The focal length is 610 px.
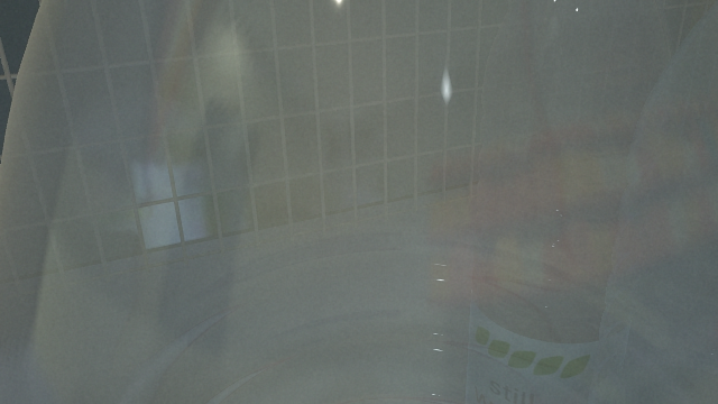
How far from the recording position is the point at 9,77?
42.0 cm
